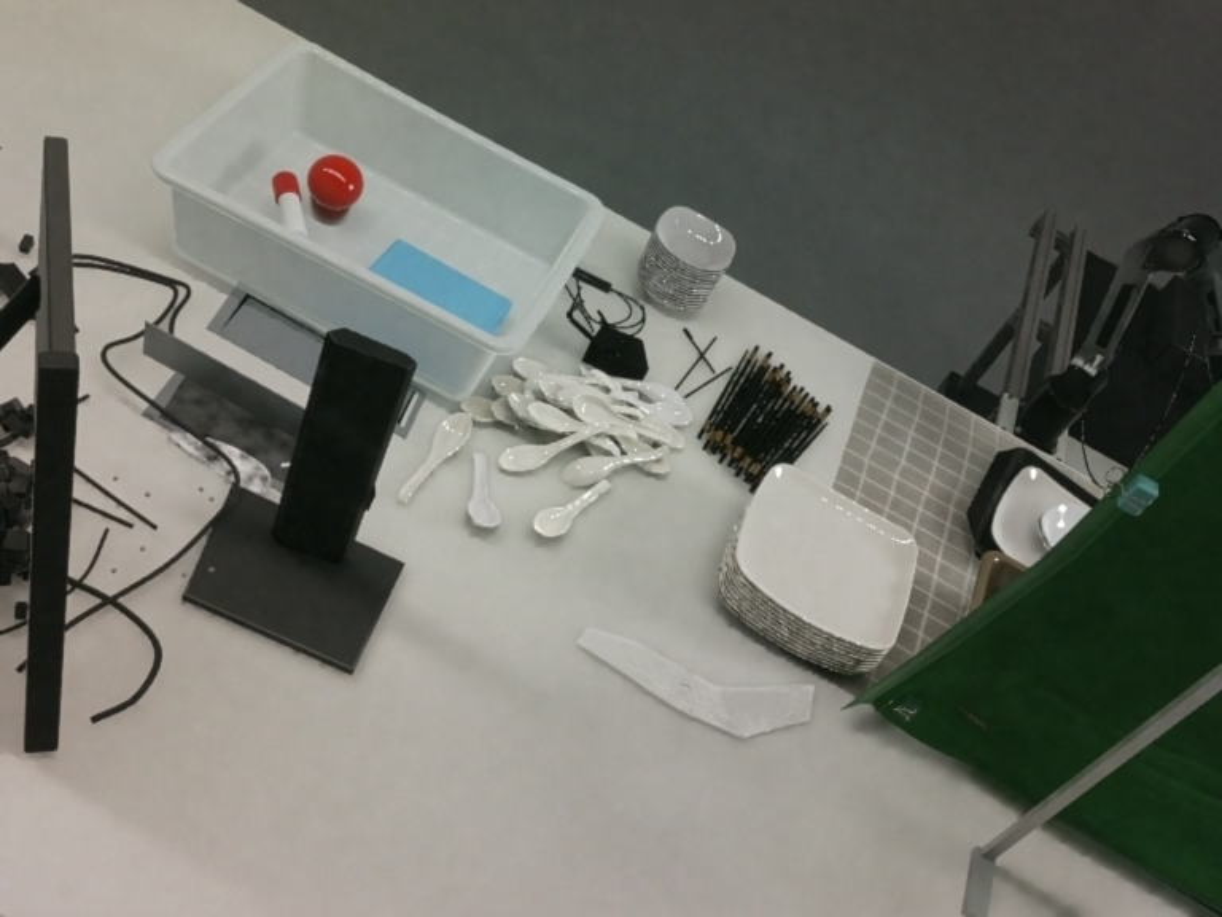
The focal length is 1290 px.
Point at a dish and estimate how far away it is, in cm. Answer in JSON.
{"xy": [686, 238], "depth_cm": 198.8}
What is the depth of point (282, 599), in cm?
140.9
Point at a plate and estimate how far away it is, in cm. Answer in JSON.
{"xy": [815, 561], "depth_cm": 166.1}
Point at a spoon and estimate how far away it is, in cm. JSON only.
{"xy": [559, 516], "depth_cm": 164.1}
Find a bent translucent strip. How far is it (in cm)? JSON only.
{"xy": [667, 682], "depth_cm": 152.4}
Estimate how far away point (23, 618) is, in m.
1.29
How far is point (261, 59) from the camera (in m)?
2.05
